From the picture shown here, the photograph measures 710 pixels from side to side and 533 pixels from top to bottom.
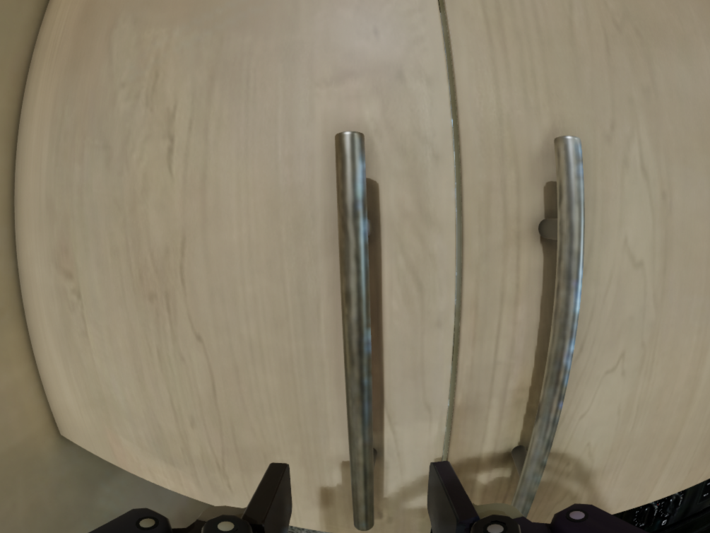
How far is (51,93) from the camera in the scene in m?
0.19

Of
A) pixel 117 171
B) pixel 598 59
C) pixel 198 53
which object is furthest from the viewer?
pixel 117 171

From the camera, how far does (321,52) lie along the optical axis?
0.15m

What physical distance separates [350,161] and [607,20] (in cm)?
18.1

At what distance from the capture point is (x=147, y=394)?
7.86 inches

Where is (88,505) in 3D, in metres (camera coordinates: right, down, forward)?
(-0.346, 0.310, 0.254)

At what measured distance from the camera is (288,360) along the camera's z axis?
0.570 feet

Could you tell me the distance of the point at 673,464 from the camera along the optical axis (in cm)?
14.0

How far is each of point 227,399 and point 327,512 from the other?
10.6 cm

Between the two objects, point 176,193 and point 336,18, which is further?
point 176,193

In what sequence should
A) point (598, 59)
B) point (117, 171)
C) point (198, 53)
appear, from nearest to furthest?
point (598, 59), point (198, 53), point (117, 171)

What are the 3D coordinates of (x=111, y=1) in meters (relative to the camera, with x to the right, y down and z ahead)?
(-0.207, -0.225, 0.165)

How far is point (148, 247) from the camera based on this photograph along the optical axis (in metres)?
0.18

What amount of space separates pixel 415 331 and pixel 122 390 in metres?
0.23

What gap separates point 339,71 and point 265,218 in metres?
0.08

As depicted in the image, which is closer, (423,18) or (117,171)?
(423,18)

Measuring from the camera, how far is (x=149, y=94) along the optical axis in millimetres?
168

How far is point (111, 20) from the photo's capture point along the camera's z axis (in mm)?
167

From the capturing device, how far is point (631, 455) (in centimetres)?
14.7

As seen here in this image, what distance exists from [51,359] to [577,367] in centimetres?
43.1

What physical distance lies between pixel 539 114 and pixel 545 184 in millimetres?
35

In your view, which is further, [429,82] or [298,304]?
[298,304]

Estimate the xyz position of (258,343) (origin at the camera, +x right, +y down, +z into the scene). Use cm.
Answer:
(-5.3, 4.2, 17.6)
